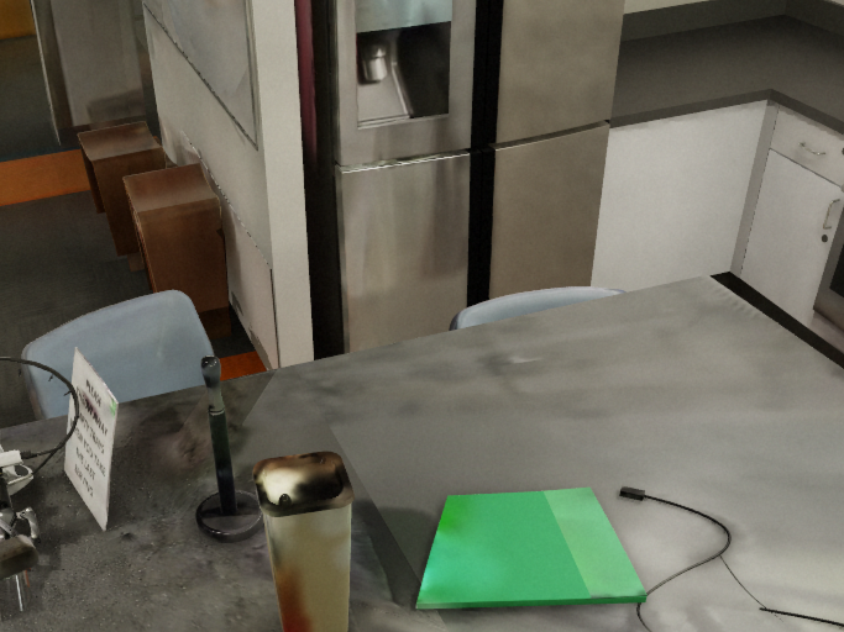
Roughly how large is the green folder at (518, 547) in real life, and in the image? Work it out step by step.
Actual size ≈ 30.6 cm
Endpoints: (430, 550), (621, 545)
Size in pixels = sqrt((621 - 430)^2 + (550 - 545)^2) = 191 px
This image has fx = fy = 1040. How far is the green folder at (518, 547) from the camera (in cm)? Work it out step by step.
Distance = focal length * actual size / size in pixels = 1040 * 30.6 / 191 = 166.6 cm
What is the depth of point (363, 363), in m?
2.185
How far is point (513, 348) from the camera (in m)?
2.195
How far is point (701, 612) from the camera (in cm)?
157.6
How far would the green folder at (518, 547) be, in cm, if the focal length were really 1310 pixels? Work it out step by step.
Distance = focal length * actual size / size in pixels = 1310 * 30.6 / 191 = 209.9 cm
